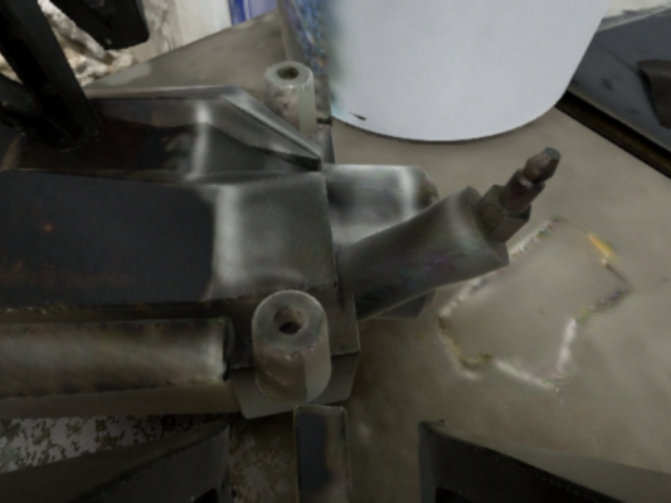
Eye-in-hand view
* **the spot at pixel (270,106) observed depth:** 14 centimeters
* **the spot at pixel (374,186) observed depth:** 13 centimeters
* **the spot at pixel (588,501) observed depth:** 4 centimeters
* **the spot at pixel (520,391) observed depth:** 14 centimeters
* **the spot at pixel (432,71) observed depth:** 18 centimeters
* **the spot at pixel (591,443) observed depth:** 14 centimeters
* **the spot at pixel (13,83) camera depth:** 10 centimeters
